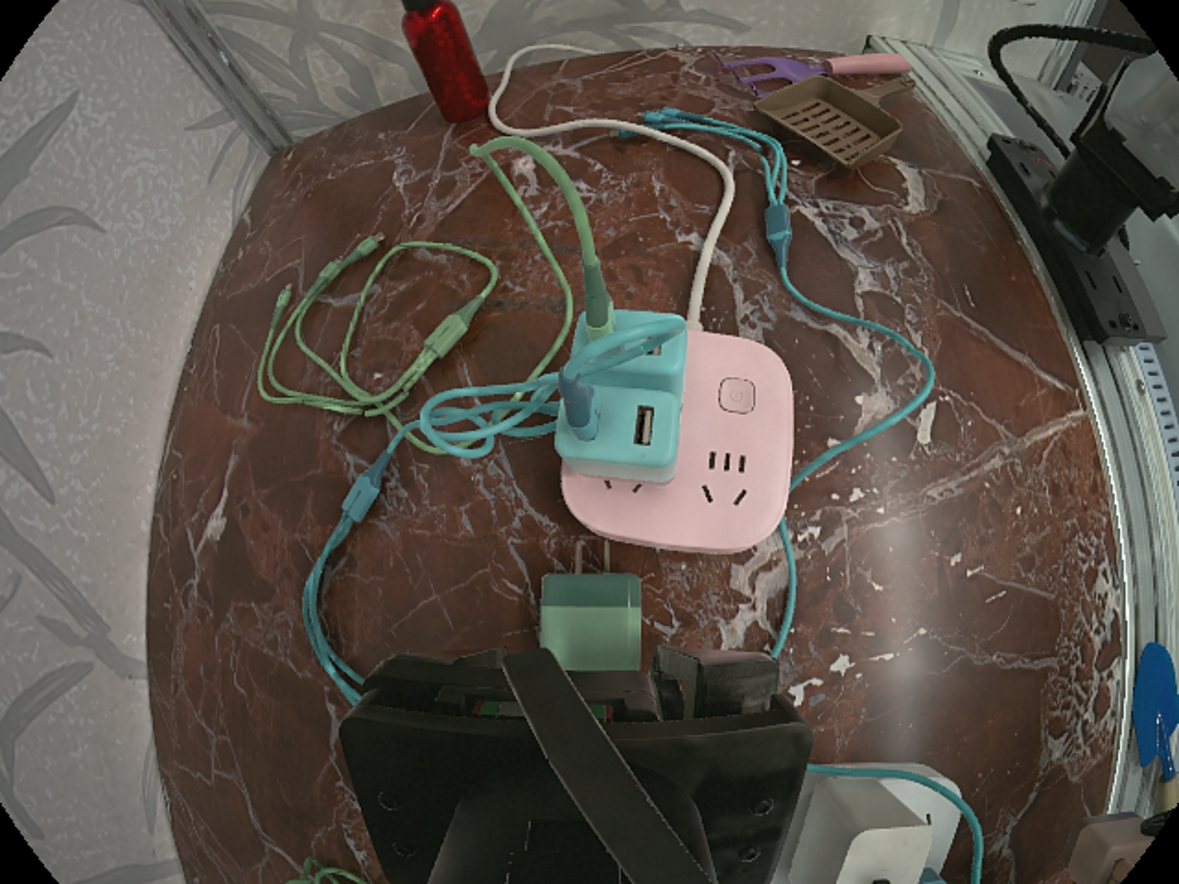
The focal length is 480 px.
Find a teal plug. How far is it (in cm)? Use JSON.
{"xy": [599, 426], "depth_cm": 15.4}
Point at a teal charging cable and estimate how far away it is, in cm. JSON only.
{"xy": [619, 337], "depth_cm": 10.7}
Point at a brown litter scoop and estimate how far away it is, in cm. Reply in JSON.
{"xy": [809, 93], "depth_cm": 28.8}
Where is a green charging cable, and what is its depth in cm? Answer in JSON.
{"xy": [433, 345], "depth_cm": 25.3}
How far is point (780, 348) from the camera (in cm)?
23.5
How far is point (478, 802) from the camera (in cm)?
7.2
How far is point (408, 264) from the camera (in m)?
0.296
